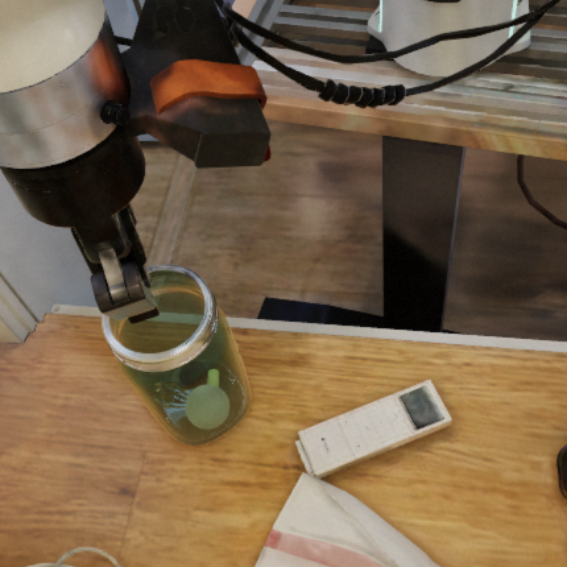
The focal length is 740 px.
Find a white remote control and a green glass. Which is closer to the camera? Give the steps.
White remote control: at (346, 437), depth: about 64.2 cm
Green glass: at (212, 379), depth: about 58.0 cm
Comparison: 58.0 < 64.2
Answer: green glass
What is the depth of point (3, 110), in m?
0.32
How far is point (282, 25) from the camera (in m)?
0.93
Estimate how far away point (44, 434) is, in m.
0.70
